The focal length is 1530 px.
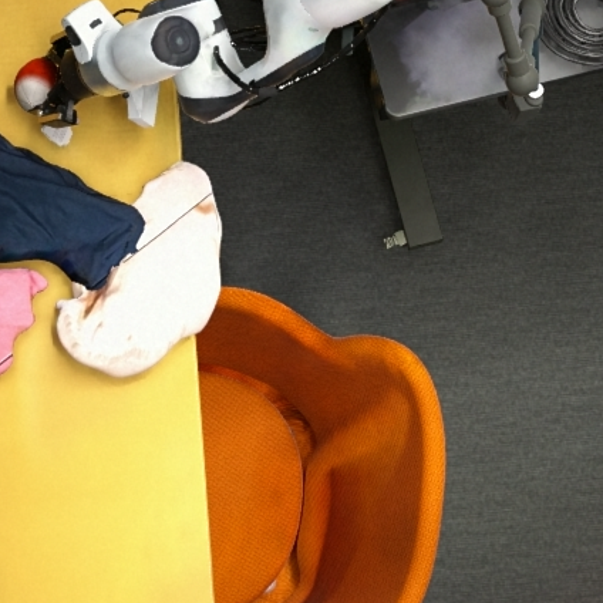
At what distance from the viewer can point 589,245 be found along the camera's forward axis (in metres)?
3.013

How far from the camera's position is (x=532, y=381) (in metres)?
2.959

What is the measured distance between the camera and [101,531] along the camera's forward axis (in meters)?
2.179

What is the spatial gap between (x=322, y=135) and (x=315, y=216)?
0.555 ft

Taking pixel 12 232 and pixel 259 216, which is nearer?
pixel 12 232

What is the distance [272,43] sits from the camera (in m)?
1.982

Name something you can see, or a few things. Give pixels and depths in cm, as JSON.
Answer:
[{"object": "navy cloth", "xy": [56, 202], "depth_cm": 221.2}]

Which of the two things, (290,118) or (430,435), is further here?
(290,118)

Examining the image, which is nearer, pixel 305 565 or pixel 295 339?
pixel 295 339

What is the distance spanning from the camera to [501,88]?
6.990ft

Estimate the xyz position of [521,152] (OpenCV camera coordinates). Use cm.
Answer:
(43.9, -29.7, 305.6)

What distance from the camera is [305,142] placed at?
307.3 centimetres

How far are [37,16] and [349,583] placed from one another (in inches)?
38.73

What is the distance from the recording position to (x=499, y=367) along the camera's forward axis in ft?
9.733

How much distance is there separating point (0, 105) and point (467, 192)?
1.071 meters

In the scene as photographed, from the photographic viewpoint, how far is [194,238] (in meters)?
2.251

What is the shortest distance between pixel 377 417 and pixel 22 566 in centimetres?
56.3

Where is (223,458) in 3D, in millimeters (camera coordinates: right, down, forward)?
(-127, 256, 2493)
